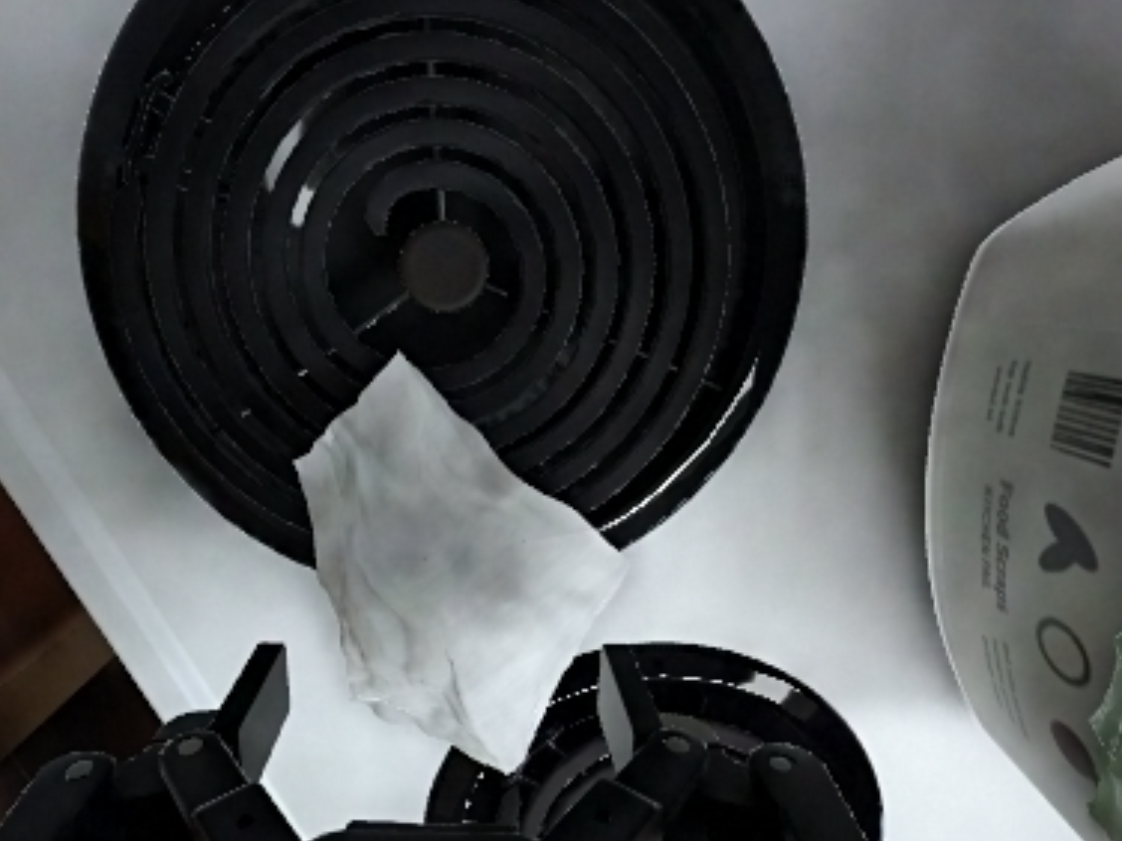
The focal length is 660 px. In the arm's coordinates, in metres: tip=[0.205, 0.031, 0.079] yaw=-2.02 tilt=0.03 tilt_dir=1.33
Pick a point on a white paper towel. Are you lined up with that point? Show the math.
White paper towel: at (464, 615)
Spot straight below the gripper: (449, 630)
Error right in the image ≈ 0.005 m
Error up in the image ≈ 0.004 m
Image right, in the arm's axes = (cos(yaw), sin(yaw)) = (cos(-2.02), sin(-2.02)) = (-0.434, -0.901)
Image up, in the arm's axes = (-sin(yaw), cos(yaw)) = (0.901, -0.434)
Move = error right × image right + error up × image up = 0.005 × (-0.434, -0.901) + 0.004 × (0.901, -0.434) = (0.001, -0.006) m
Target = tip + move = (0.205, 0.031) + (0.001, -0.006) = (0.206, 0.025) m
Length of the move = √(0.001² + (-0.006)²) = 0.006 m
Lined up (within 0.02 m)? 0.006 < 0.02, so yes
